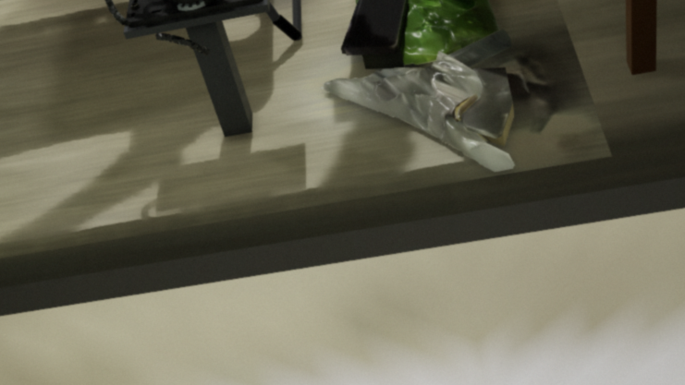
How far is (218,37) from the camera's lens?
1494 millimetres

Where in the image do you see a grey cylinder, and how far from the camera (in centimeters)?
[478, 47], 161.6 centimeters

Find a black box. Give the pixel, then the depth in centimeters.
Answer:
[385, 18], 167.5 centimeters

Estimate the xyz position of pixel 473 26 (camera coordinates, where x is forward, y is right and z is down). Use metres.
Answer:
(1.659, 0.208, -0.264)

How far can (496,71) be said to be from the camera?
1.561 meters

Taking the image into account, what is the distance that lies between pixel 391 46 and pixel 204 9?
323 millimetres

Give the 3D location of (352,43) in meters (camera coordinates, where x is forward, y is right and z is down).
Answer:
(1.646, 0.016, -0.236)

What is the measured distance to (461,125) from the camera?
1505mm

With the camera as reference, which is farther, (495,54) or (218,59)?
(495,54)

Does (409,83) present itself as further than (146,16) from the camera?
Yes

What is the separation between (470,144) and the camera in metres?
1.476

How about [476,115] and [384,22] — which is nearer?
[476,115]

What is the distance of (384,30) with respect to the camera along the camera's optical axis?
1.653 m

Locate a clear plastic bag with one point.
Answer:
(412, 98)

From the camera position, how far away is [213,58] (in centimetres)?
152.0

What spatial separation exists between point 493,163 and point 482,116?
0.081 m

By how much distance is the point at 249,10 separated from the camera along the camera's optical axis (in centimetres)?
144.1

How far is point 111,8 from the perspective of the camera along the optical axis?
1430 millimetres

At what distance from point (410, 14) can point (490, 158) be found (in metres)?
0.357

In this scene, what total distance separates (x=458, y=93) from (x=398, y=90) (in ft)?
0.329
